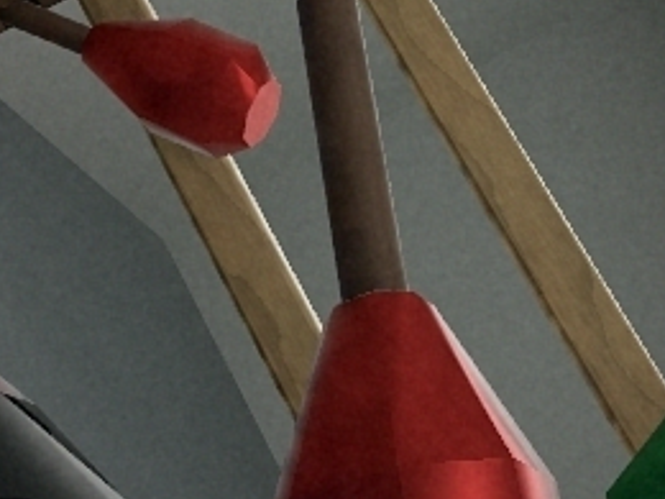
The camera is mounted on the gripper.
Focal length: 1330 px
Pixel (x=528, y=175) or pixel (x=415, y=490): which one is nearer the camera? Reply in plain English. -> Pixel (x=415, y=490), I think.
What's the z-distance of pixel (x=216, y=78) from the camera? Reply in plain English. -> Somewhere near 17.2 centimetres.
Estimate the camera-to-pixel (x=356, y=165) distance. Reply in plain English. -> It's about 8.1 centimetres away.
